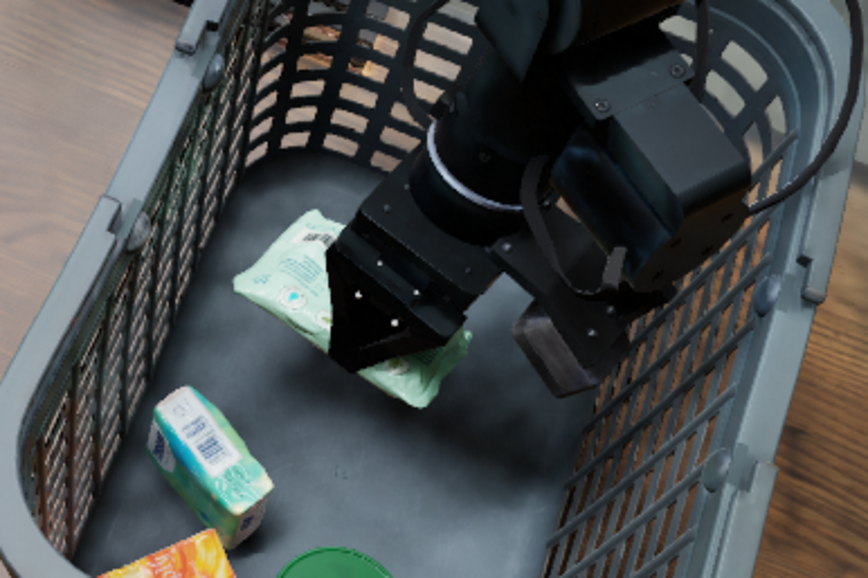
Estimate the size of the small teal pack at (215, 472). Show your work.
Real size ≈ 7.9 cm
Opposite edges: (159, 405), (258, 523)
Size in the image = √((258 − 159)² + (523 − 405)²) = 154 px
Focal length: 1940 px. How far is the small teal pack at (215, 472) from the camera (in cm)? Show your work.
Depth = focal length × real size ÷ size in the image = 1940 × 7.9 ÷ 154 = 99.5 cm
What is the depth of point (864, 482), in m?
1.110
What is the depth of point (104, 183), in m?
1.142
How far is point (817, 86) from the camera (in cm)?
90.4
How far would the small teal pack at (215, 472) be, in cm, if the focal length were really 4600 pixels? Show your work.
Depth = focal length × real size ÷ size in the image = 4600 × 7.9 ÷ 154 = 236.0 cm
